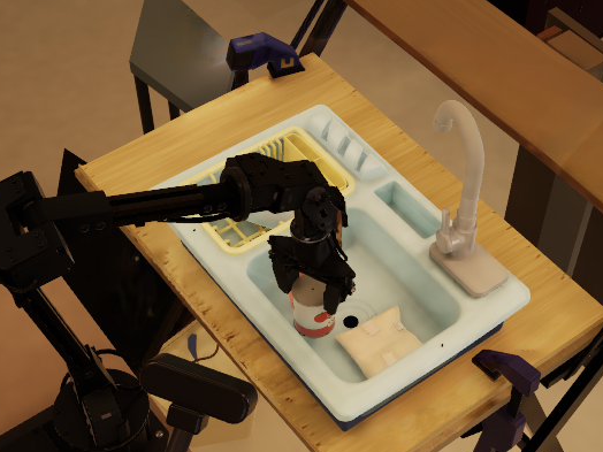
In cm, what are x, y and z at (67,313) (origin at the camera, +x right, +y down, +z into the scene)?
(-28.1, 10.5, 127.4)

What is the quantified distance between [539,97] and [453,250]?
31.5 centimetres

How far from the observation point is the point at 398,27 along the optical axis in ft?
4.814

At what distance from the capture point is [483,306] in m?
1.144

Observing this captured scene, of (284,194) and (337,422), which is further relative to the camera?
(337,422)

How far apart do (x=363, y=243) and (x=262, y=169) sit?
0.326 meters

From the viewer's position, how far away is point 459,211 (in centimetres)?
113.6

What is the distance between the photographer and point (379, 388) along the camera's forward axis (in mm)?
1077

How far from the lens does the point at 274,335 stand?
112.1cm

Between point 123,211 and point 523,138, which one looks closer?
point 123,211

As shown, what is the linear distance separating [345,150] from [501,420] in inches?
14.70

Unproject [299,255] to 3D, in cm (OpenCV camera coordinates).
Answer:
(-0.2, 3.0, 107.2)

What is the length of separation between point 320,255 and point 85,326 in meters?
0.352

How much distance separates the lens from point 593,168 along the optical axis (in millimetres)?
1286

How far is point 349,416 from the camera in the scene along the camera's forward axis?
1059mm

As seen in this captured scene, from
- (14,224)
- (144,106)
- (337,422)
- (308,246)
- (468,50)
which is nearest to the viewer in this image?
(14,224)

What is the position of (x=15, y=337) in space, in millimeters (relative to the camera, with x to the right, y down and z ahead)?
(-337, 132, 1252)

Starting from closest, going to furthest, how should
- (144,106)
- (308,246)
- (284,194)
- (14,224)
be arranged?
(14,224) → (284,194) → (308,246) → (144,106)

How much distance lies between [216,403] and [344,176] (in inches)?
20.67

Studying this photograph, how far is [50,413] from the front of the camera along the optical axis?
1175 mm

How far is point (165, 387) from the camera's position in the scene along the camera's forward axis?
802mm

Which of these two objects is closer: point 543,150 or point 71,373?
point 71,373

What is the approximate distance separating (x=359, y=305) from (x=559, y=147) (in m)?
0.328
